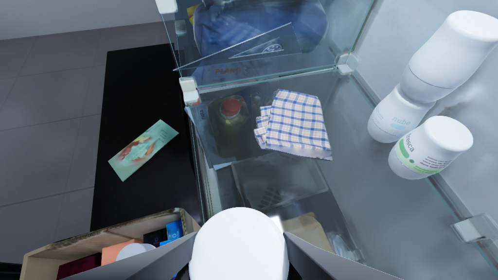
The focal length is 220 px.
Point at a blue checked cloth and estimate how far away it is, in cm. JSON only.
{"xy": [293, 127], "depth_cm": 32.2}
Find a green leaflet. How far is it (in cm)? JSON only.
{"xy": [133, 150], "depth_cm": 63.7}
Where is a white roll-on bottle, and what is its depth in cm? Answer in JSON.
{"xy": [424, 141], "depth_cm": 23.4}
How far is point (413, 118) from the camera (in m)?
0.261
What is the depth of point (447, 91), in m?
0.221
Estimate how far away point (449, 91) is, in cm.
22.3
